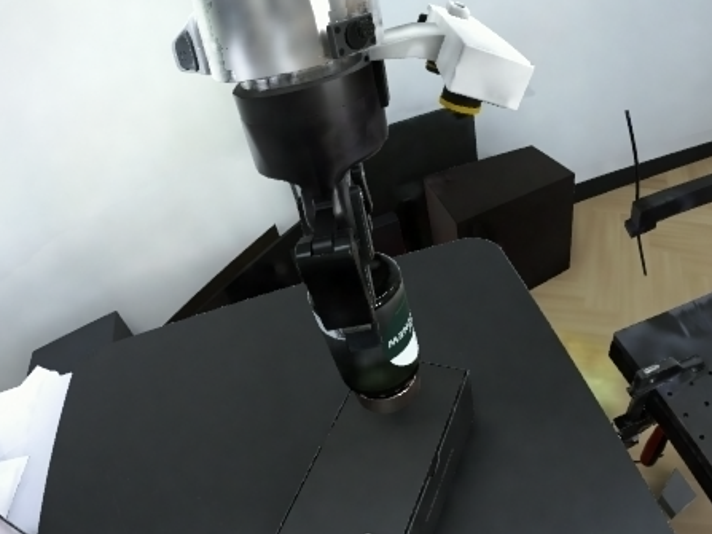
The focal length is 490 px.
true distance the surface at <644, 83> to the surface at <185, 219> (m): 1.84
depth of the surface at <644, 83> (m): 1.69
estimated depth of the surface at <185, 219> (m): 1.50
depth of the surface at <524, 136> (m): 1.69
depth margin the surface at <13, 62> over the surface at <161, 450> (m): 0.53
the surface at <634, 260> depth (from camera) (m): 1.59
